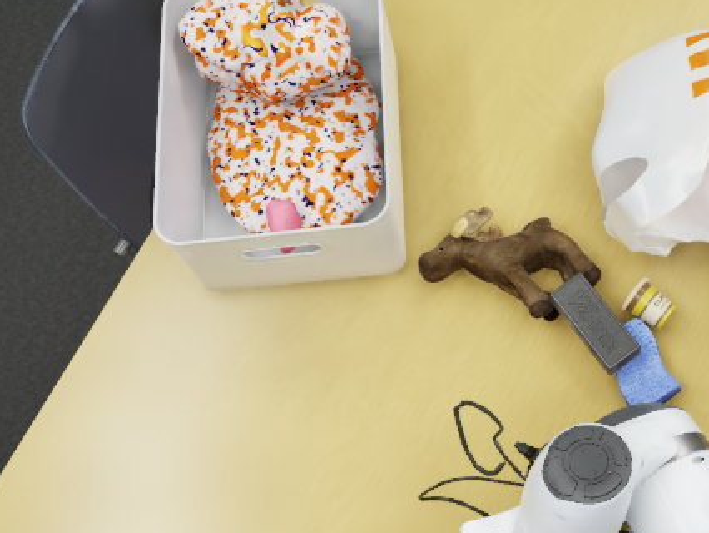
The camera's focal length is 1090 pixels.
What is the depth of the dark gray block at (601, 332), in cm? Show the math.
Real size ≈ 12.9 cm
Opposite edges: (562, 283), (627, 364)
Apparent size = √((627 − 562)² + (364 − 283)²) = 104 px
Depth = focal length × real size ÷ apparent size = 1090 × 12.9 ÷ 104 = 135.2 cm
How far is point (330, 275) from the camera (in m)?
1.43
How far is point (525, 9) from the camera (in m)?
1.59
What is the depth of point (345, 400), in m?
1.39
